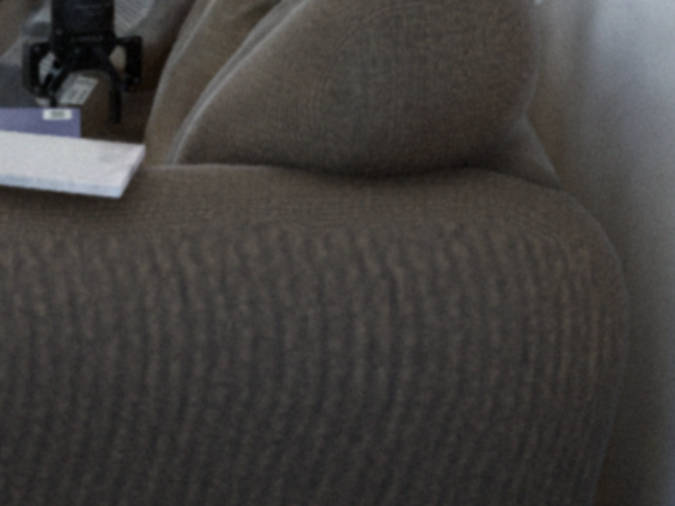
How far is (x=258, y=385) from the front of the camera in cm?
186.0

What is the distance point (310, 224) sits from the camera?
1.86m

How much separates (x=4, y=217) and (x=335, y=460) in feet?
1.02

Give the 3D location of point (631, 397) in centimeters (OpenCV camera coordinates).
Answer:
(26.6, 13.1, 228.9)

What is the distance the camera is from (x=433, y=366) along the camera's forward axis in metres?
1.85

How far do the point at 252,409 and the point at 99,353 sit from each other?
4.82 inches

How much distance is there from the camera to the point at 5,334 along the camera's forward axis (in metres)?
1.83

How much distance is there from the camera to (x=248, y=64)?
1964 mm

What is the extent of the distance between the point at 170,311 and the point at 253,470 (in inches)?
5.97

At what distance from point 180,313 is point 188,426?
0.09 metres

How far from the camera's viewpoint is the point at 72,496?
1.92 m

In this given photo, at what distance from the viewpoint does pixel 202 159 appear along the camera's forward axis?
1990mm

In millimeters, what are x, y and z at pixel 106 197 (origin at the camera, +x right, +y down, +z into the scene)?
(-173, -42, 1875)

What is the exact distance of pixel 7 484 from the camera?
1.90 metres
